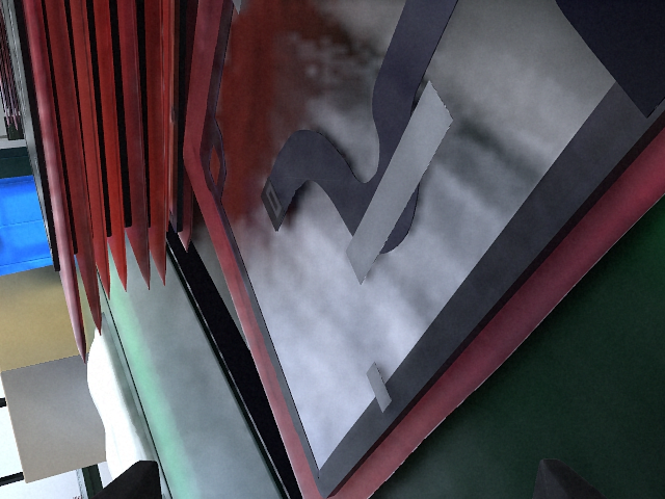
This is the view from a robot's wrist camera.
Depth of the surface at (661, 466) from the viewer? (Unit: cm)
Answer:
11.5 cm
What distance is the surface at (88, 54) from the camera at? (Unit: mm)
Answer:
297 mm
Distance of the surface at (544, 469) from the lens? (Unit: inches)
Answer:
4.0 in
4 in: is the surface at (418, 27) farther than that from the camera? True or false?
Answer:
true
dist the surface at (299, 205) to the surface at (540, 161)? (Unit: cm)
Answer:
10.5 cm
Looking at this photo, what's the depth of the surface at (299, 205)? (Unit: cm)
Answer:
20.8 cm
